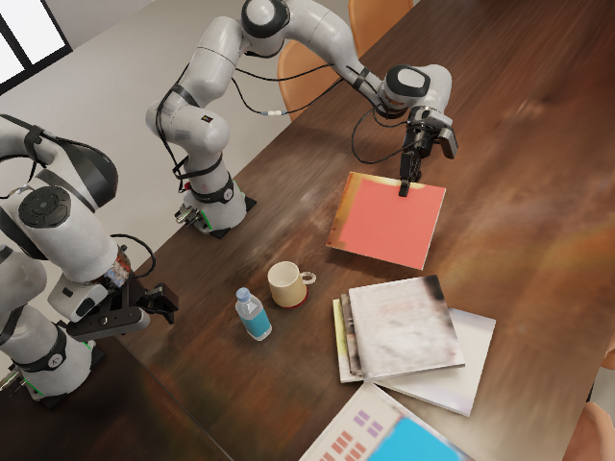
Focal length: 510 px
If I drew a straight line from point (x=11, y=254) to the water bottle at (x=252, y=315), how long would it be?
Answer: 0.52 m
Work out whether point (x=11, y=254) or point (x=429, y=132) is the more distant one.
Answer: Point (x=429, y=132)
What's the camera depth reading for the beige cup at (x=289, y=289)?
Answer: 1.25 m
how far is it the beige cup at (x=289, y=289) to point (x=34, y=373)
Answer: 0.62 m
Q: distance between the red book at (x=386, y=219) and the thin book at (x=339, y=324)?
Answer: 0.29 m
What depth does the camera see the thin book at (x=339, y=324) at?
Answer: 1.21 m
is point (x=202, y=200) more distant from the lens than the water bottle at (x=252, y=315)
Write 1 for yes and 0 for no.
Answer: 1
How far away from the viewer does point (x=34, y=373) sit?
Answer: 1.19 m
